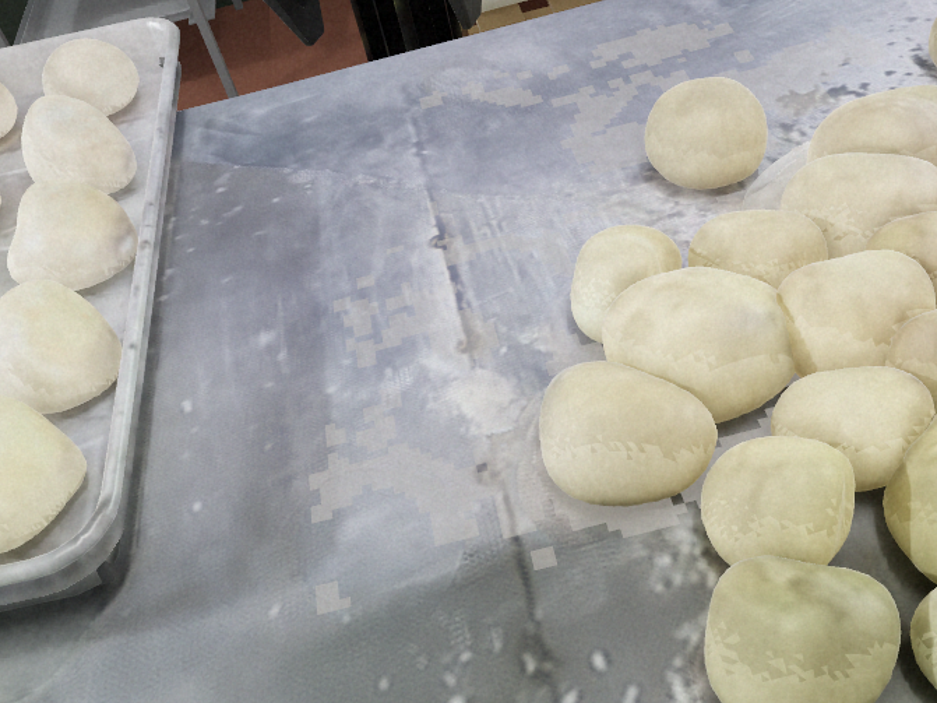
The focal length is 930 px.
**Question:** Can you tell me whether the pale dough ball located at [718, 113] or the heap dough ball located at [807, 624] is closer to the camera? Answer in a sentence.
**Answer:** It's the heap dough ball.

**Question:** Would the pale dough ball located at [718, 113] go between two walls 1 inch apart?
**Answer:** nope

